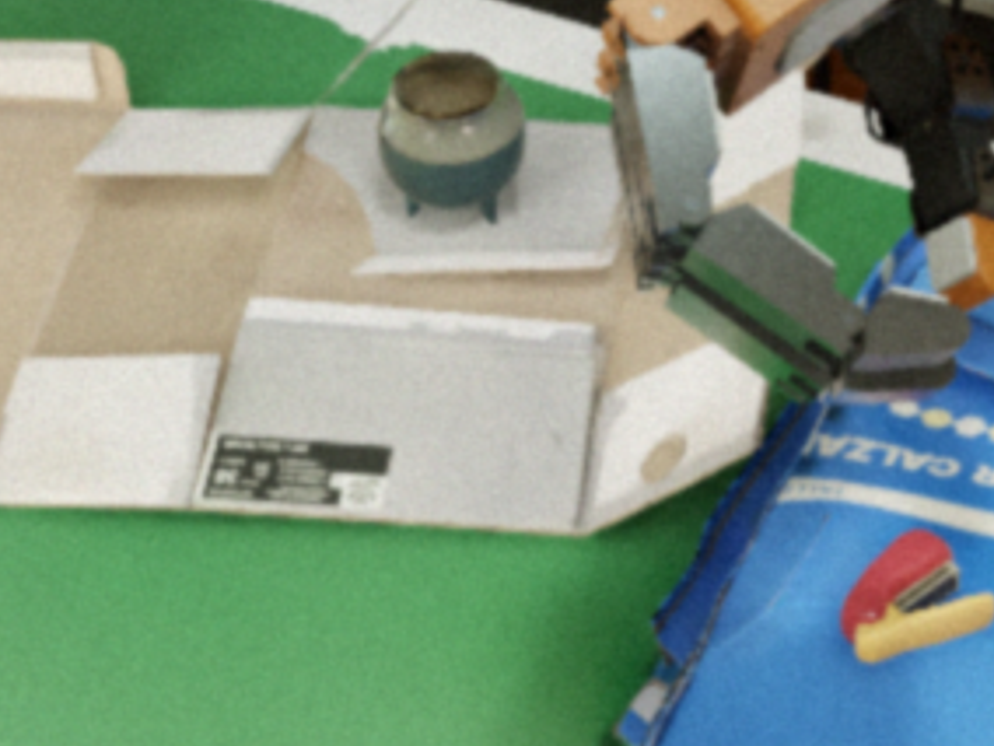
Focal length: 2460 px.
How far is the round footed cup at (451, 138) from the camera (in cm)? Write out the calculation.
Actual size ≈ 8.9 cm
Opposite edges: (451, 49), (451, 209)
Apparent size = 209 - 49 = 160 px
Depth = focal length × actual size / apparent size = 2460 × 8.9 / 160 = 136.8 cm
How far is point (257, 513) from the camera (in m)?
1.205
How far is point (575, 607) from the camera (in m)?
1.159
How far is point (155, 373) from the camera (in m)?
1.266
